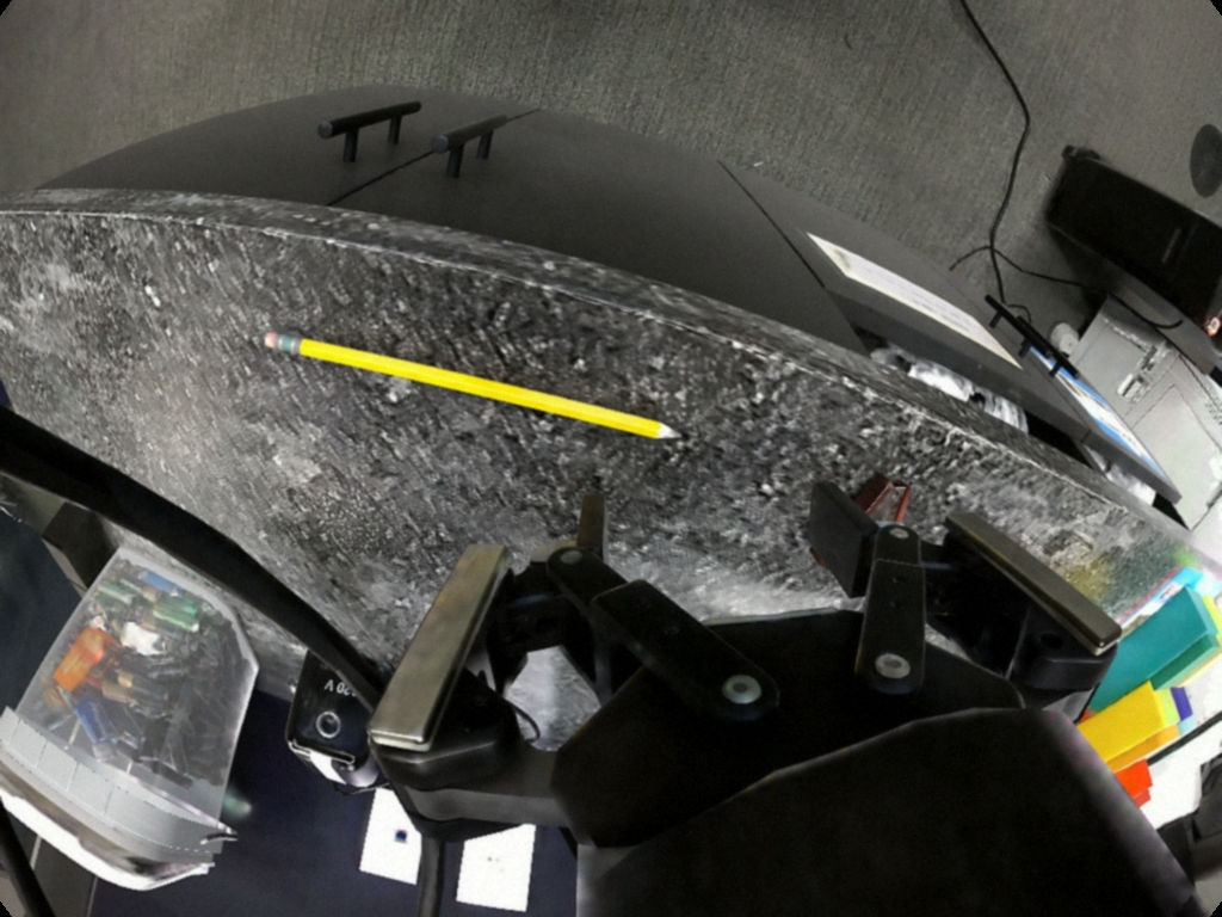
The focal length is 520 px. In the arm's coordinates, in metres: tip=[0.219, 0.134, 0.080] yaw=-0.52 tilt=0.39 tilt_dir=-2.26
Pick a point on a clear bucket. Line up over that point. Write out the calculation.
Clear bucket: at (164, 728)
Going straight down, the gripper lands at: (695, 409)
Error right in the image ~ -0.383 m
Error up in the image ~ -0.188 m
Image right, in the arm's axes = (cos(yaw), sin(yaw)) = (cos(-0.52), sin(-0.52)) = (0.868, -0.497)
Image up, in the arm's axes = (-sin(yaw), cos(yaw)) = (0.497, 0.868)
Move = error right * image right + error up * image up = -0.383 * (0.868, -0.497) + (-0.188) * (0.497, 0.868) = (-0.426, 0.027) m
New position = tip + move = (0.219, 0.134) + (-0.426, 0.027) = (-0.207, 0.161) m
Distance to move = sqrt((-0.426)**2 + 0.027**2) = 0.427 m
Lined up before the move (within 0.02 m)? 0.427 >= 0.02, so no
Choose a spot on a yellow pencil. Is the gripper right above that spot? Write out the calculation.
Yellow pencil: at (635, 426)
Going straight down, the gripper lands at: (695, 409)
Error right in the image ~ -0.024 m
Error up in the image ~ -0.004 m
Image right, in the arm's axes = (cos(yaw), sin(yaw)) = (cos(-0.52), sin(-0.52)) = (0.868, -0.497)
Image up, in the arm's axes = (-sin(yaw), cos(yaw)) = (0.497, 0.868)
Move = error right * image right + error up * image up = -0.024 * (0.868, -0.497) + (-0.004) * (0.497, 0.868) = (-0.023, 0.008) m
New position = tip + move = (0.219, 0.134) + (-0.023, 0.008) = (0.196, 0.142) m
Distance to move = sqrt((-0.023)**2 + 0.008**2) = 0.024 m
Lined up (within 0.02 m)? 0.024 >= 0.02, so no
